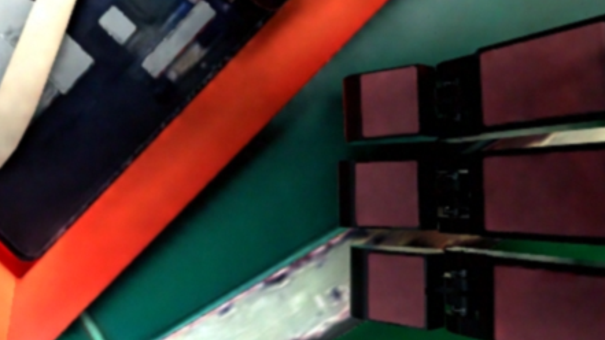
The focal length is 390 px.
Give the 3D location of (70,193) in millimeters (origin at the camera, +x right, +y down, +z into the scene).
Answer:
(-91, 9, 135)

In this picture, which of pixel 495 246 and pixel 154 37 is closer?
pixel 154 37

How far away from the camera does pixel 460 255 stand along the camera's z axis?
148mm

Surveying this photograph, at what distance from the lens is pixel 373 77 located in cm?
15.3

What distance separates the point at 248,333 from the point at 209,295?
24mm

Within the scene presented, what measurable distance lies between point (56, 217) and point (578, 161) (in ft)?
0.56

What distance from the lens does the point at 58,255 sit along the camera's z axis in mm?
123

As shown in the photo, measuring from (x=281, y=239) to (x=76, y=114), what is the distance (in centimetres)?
10.2

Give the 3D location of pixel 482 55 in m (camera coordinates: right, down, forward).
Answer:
(0.053, -0.036, 0.142)

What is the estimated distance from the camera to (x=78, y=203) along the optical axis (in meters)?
0.14

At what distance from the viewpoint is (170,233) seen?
167 mm

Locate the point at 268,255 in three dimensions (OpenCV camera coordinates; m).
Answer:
(-0.018, 0.039, 0.176)

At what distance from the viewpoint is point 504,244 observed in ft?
0.66

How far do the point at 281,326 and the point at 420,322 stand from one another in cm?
6.2

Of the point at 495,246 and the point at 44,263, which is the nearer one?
the point at 44,263

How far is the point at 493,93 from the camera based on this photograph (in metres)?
0.14

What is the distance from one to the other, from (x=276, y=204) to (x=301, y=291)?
4.0cm

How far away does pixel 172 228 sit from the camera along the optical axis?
0.547ft

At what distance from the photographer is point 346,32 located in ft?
0.47

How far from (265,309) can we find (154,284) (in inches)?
2.03
